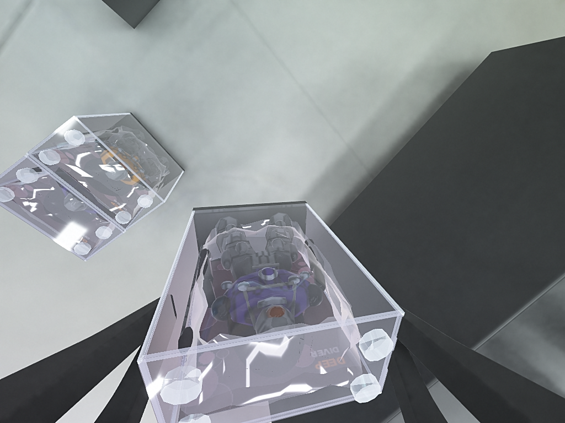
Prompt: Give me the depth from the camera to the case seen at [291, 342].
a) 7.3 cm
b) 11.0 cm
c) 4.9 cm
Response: a

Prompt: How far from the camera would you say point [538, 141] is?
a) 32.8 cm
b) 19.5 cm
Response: b

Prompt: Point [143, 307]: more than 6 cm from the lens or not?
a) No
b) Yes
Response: b

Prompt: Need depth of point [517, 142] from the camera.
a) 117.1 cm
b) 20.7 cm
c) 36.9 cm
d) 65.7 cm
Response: b

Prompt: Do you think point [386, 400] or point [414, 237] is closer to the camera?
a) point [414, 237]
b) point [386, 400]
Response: b

